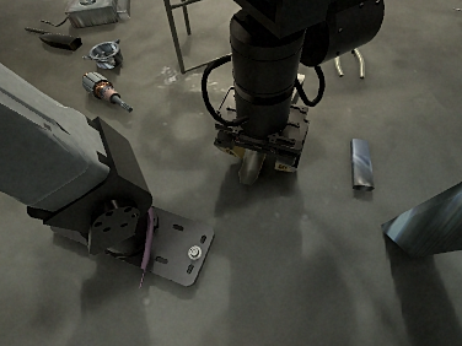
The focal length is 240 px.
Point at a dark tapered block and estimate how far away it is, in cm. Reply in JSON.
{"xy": [64, 42], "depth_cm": 51.2}
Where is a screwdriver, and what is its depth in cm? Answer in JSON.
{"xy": [252, 173], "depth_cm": 32.1}
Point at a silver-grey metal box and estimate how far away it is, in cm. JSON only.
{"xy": [108, 10], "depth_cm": 55.7}
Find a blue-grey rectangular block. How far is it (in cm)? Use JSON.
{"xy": [359, 151], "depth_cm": 34.9}
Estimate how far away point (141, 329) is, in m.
0.252
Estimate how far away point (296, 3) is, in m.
0.134
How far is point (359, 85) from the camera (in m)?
0.444
